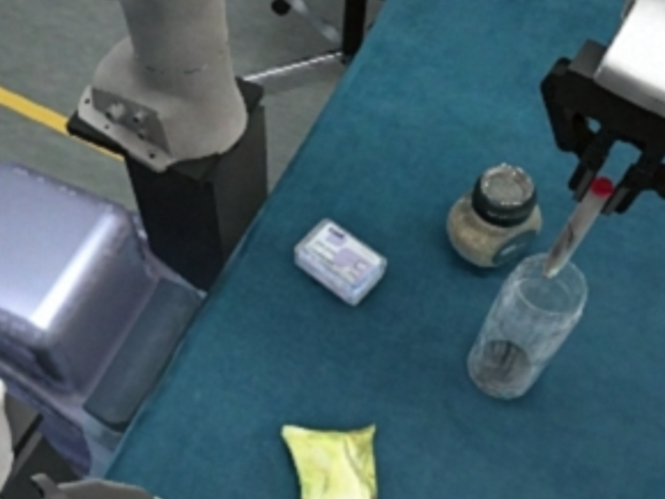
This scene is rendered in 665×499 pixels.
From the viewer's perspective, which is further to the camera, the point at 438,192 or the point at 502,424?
the point at 438,192

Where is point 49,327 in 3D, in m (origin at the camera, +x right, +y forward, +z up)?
(-0.309, 0.825, -0.086)

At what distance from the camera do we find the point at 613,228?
95.3cm

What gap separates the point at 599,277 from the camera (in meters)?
0.919

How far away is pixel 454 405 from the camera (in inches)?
32.77

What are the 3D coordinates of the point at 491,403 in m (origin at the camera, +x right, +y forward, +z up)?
(0.157, 0.836, -0.156)

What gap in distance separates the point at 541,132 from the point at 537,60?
12.2cm

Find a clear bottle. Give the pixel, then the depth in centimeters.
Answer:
(516,343), 73.0 centimeters

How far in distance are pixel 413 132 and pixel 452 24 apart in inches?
8.02

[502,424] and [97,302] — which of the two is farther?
[97,302]

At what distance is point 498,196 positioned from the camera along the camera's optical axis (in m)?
0.848

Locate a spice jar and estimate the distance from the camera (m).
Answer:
[470, 244], 0.870 m

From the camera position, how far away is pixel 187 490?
76.9cm

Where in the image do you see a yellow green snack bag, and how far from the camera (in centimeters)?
(344, 458), 76.6 centimeters

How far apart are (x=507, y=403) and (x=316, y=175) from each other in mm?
342

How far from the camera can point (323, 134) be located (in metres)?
1.007

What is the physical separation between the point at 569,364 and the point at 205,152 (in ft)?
1.551

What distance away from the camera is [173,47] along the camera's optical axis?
0.813 metres

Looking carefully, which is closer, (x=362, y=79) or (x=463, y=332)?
(x=463, y=332)

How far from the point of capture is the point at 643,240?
94.7cm
